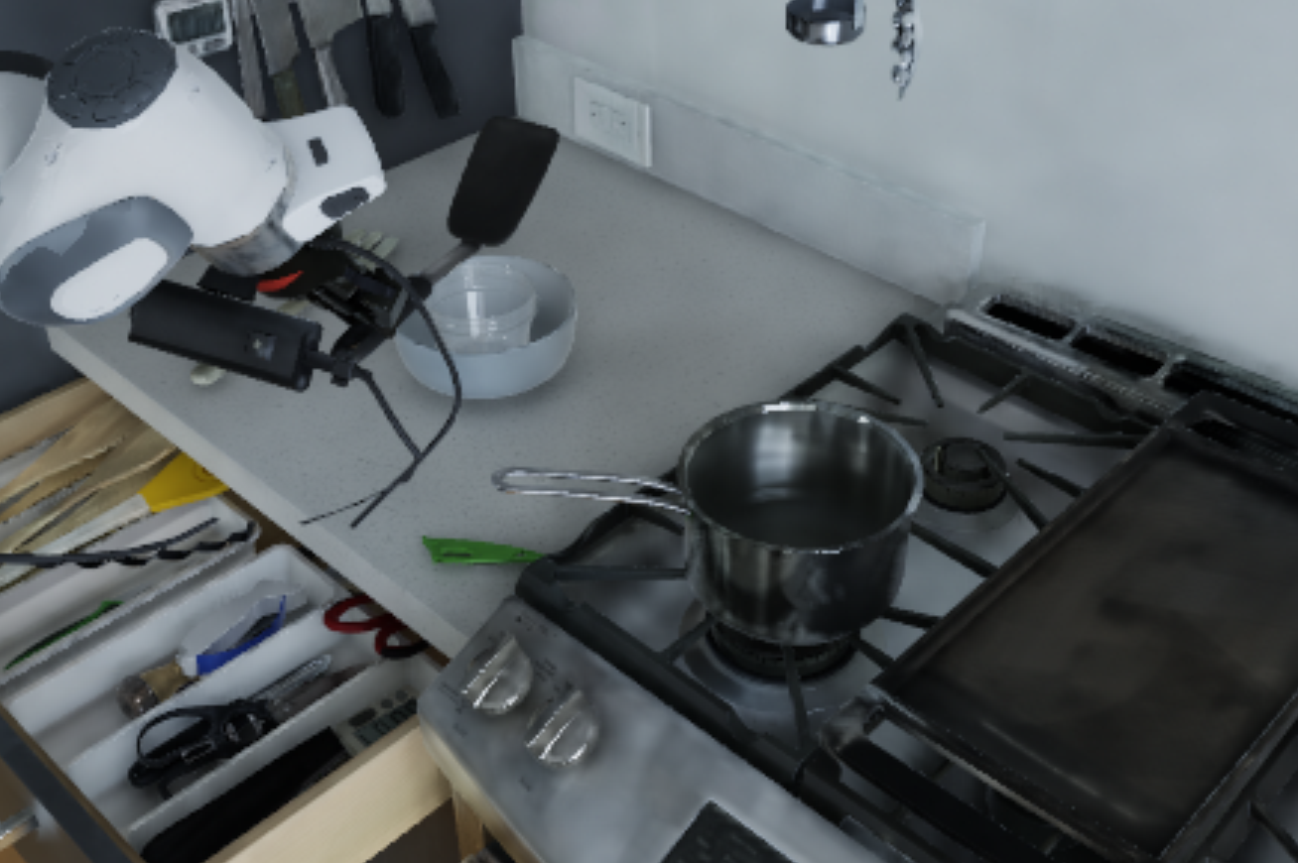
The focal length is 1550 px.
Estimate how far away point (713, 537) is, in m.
1.070
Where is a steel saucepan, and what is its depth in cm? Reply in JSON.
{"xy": [808, 572], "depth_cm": 105.0}
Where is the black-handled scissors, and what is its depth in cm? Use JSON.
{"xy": [287, 700], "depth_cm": 130.3}
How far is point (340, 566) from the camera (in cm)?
128.3
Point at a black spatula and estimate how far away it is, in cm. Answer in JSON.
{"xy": [516, 156], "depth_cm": 129.4}
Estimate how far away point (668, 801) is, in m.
1.025
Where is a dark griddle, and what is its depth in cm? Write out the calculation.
Pixel: (1248, 617)
Edges: (1033, 538), (1280, 737)
Span in the image = sqrt((1280 - 1033)^2 + (737 - 538)^2) = 317 px
Real span ≈ 22.6 cm
Distance = focal length * real span / span in the image = 1550 * 22.6 / 317 = 110.5 cm
